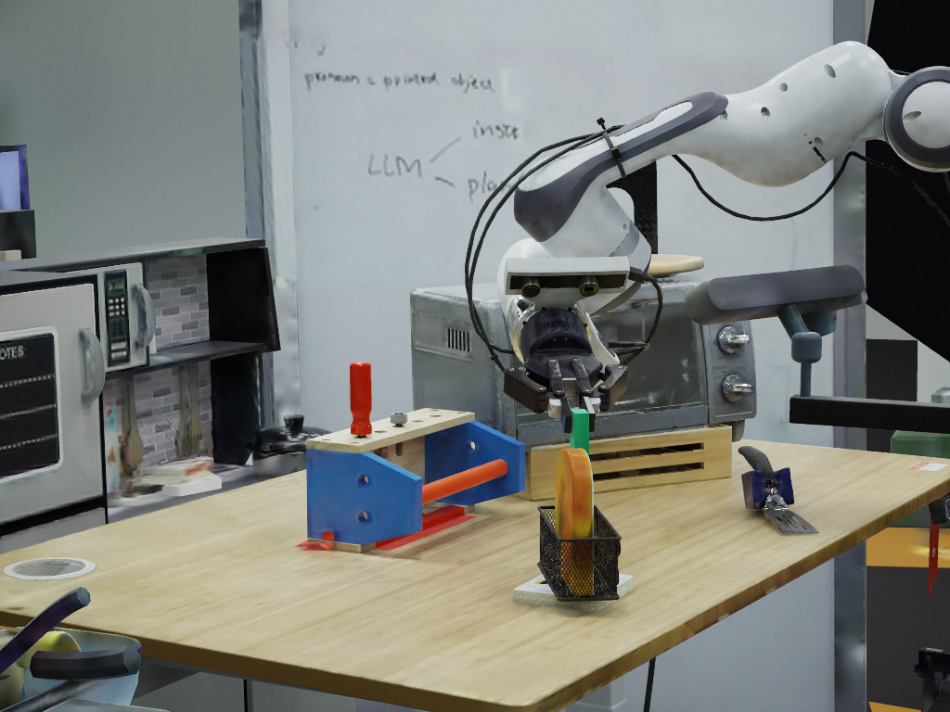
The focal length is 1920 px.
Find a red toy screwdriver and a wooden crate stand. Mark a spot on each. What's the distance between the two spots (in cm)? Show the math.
Red toy screwdriver: pixel (361, 428), depth ≈ 210.0 cm
Wooden crate stand: pixel (702, 460), depth ≈ 245.6 cm
Gap in the image plane ≈ 41.9 cm
Depth gap = 245.6 − 210.0 = 35.6 cm
Straight-line distance = √(gap in the image plane² + depth gap²) = √(41.9² + 35.6²) = 55.0 cm
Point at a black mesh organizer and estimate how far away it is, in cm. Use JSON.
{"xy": [549, 568], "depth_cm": 189.2}
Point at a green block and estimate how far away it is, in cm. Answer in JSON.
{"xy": [582, 433], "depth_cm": 192.6}
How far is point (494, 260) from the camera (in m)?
3.373
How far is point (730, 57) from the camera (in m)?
3.221
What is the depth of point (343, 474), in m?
2.080
